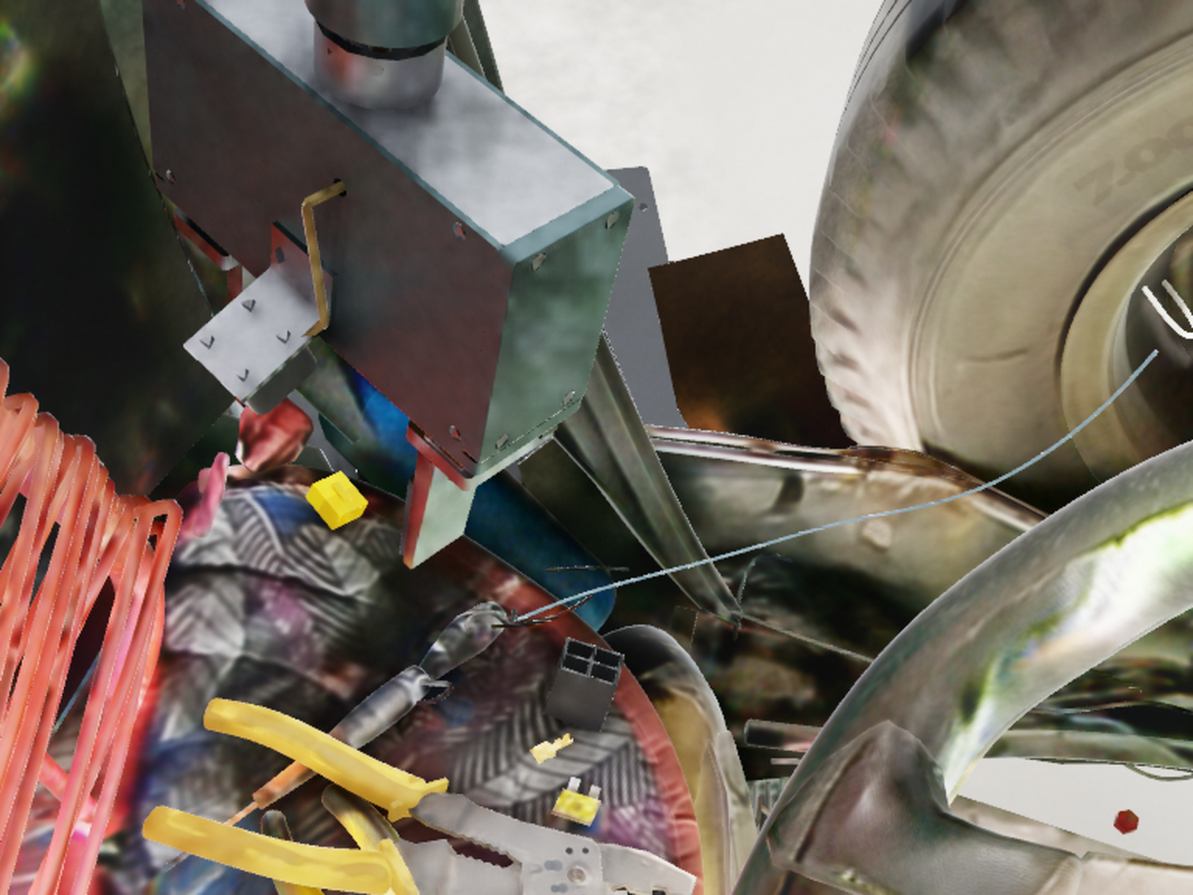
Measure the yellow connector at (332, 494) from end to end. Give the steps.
True span ≈ 2.5 cm
Opposite edges: (321, 480), (352, 519)
Span in the image = √((352 - 321)² + (519 - 480)²) = 50 px
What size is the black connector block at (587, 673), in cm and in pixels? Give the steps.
True span ≈ 3.7 cm
Opposite edges: (572, 722), (596, 646)
Span in the image = √((596 - 572)² + (722 - 646)²) = 80 px
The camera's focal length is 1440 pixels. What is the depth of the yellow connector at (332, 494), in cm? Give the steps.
Distance from the camera = focal length · true span / span in the image = 1440 · 2.5 / 50 = 72.0 cm
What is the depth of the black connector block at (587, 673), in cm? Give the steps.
Distance from the camera = focal length · true span / span in the image = 1440 · 3.7 / 80 = 66.6 cm
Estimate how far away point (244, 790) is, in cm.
64.7
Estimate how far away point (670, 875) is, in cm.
61.8
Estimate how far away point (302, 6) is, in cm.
39.4
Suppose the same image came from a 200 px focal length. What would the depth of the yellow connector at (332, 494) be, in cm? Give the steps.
Distance from the camera = focal length · true span / span in the image = 200 · 2.5 / 50 = 10.0 cm
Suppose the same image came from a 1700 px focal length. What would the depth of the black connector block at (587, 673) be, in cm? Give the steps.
Distance from the camera = focal length · true span / span in the image = 1700 · 3.7 / 80 = 78.6 cm
